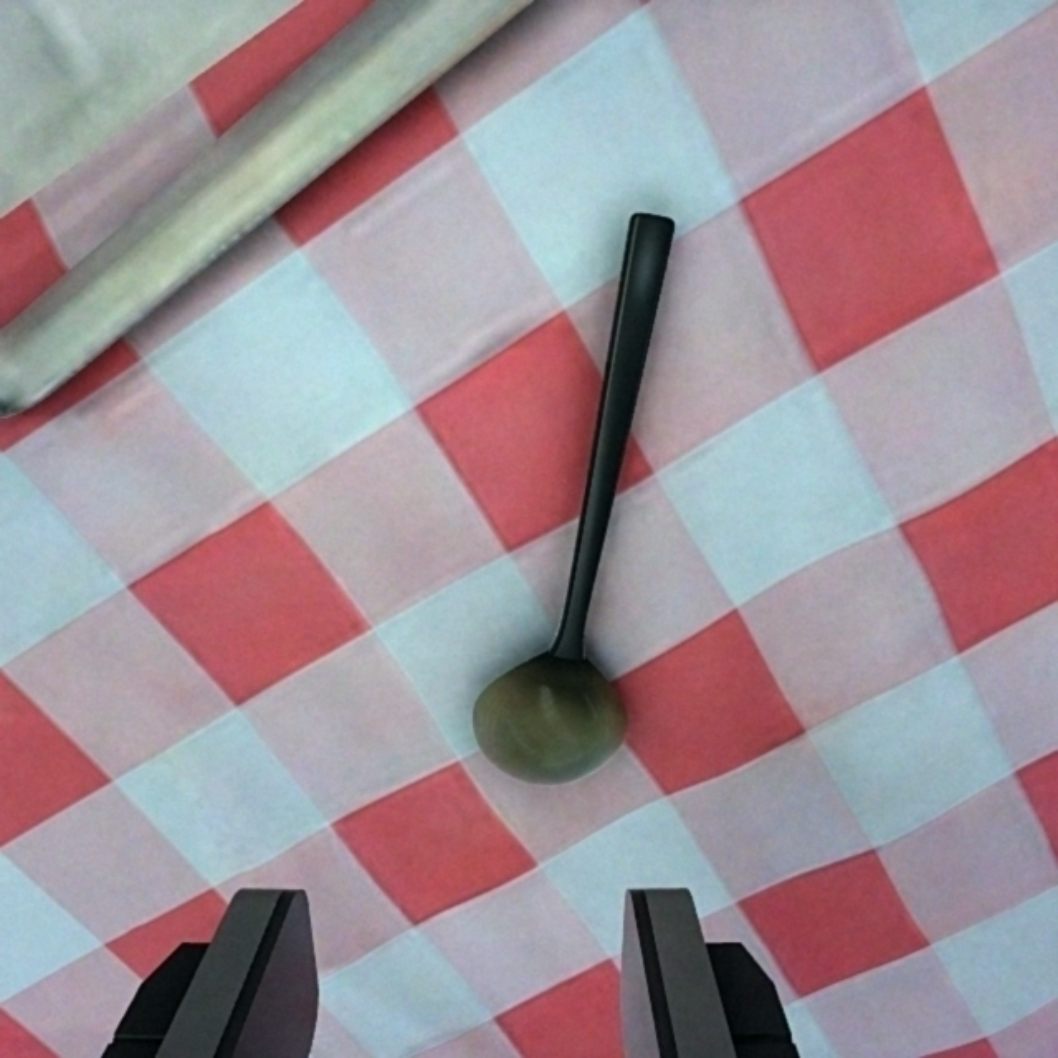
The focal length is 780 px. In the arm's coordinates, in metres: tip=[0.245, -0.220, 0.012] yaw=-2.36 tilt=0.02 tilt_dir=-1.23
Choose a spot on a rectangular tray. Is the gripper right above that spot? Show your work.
Rectangular tray: at (177, 250)
Going straight down, the gripper lands at: (495, 597)
Error right in the picture ≈ -0.059 m
Error up in the picture ≈ 0.077 m
Picture right, in the arm's axes = (cos(yaw), sin(yaw)) = (cos(-2.36), sin(-2.36)) = (-0.710, -0.704)
Picture up, in the arm's axes = (-sin(yaw), cos(yaw)) = (0.704, -0.710)
Move = error right × picture right + error up × picture up = -0.059 × (-0.710, -0.704) + 0.077 × (0.704, -0.710) = (0.096, -0.013) m
Target = tip + move = (0.245, -0.220) + (0.096, -0.013) = (0.341, -0.233) m
Distance to move = √(0.096² + (-0.013)²) = 0.097 m
Lined up (within 0.02 m)? 0.097 ≥ 0.02, so no
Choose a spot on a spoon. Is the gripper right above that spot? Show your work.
Spoon: at (576, 711)
Going straight down, the gripper lands at: (495, 597)
Error right in the picture ≈ 0.019 m
Error up in the picture ≈ -0.022 m
Picture right, in the arm's axes = (cos(yaw), sin(yaw)) = (cos(-2.36), sin(-2.36)) = (-0.710, -0.704)
Picture up, in the arm's axes = (-sin(yaw), cos(yaw)) = (0.704, -0.710)
Move = error right × picture right + error up × picture up = 0.019 × (-0.710, -0.704) + (-0.022) × (0.704, -0.710) = (-0.029, 0.002) m
Target = tip + move = (0.245, -0.220) + (-0.029, 0.002) = (0.216, -0.218) m
Distance to move = √((-0.029)² + 0.002²) = 0.029 m
Lined up (within 0.02 m)? 0.029 ≥ 0.02, so no
